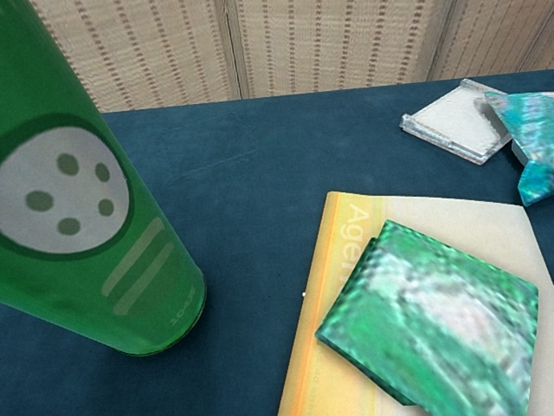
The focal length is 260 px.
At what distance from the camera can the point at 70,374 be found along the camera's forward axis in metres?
0.167

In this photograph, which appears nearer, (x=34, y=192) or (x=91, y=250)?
(x=34, y=192)

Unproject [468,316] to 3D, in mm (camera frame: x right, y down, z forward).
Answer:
(103, 58, 139)

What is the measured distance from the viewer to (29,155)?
0.209 ft

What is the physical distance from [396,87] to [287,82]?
0.369m

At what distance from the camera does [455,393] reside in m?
0.123

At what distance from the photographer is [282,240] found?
222 mm

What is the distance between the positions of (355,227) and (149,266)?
15.9cm

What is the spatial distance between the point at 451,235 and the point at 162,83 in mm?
665

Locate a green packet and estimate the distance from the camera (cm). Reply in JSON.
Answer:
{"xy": [433, 301], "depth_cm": 14.5}

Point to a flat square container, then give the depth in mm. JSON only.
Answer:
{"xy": [447, 121], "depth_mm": 302}

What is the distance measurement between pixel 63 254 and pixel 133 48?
2.055 ft

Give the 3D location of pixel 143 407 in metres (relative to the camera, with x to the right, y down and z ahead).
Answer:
(-0.079, 0.118, 0.153)

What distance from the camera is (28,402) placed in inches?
6.24

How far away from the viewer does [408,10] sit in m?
0.481

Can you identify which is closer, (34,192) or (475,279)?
(34,192)

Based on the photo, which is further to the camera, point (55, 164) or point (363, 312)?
point (363, 312)

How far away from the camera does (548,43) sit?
2.417 ft

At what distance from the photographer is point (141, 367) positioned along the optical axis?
0.167 metres
